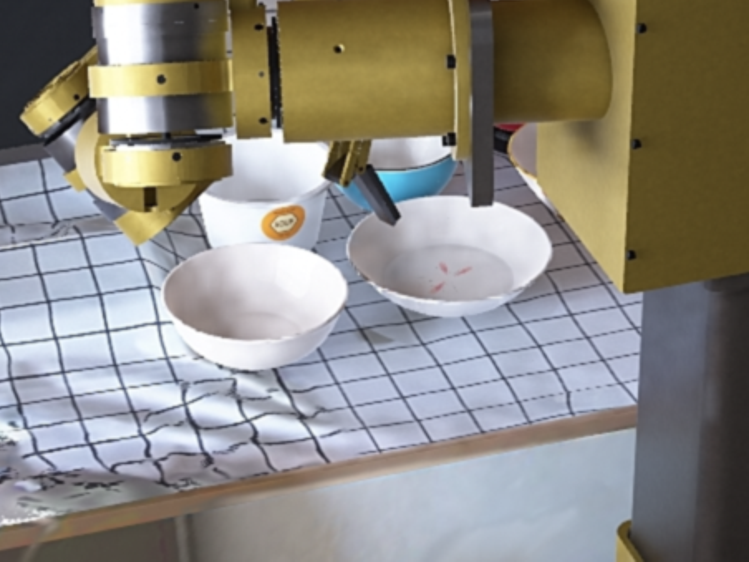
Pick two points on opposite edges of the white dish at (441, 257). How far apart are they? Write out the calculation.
True size ≈ 18.7 cm
Edges: (347, 256), (551, 256)
Apparent size = 551 - 347 = 204 px
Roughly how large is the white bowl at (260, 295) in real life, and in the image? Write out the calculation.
True size ≈ 16.2 cm
Edges: (162, 305), (344, 305)
Apparent size = 344 - 162 = 182 px
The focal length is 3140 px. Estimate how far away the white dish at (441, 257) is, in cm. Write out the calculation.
Distance = focal length * true size / apparent size = 3140 * 18.7 / 204 = 287.8 cm
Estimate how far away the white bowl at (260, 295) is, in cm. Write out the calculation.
Distance = focal length * true size / apparent size = 3140 * 16.2 / 182 = 279.5 cm
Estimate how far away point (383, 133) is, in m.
2.226
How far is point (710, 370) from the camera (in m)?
2.341
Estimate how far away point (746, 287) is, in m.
2.302
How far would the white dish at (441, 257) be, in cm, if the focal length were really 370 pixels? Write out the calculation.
Distance = focal length * true size / apparent size = 370 * 18.7 / 204 = 33.9 cm
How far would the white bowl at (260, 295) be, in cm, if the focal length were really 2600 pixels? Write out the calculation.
Distance = focal length * true size / apparent size = 2600 * 16.2 / 182 = 231.4 cm
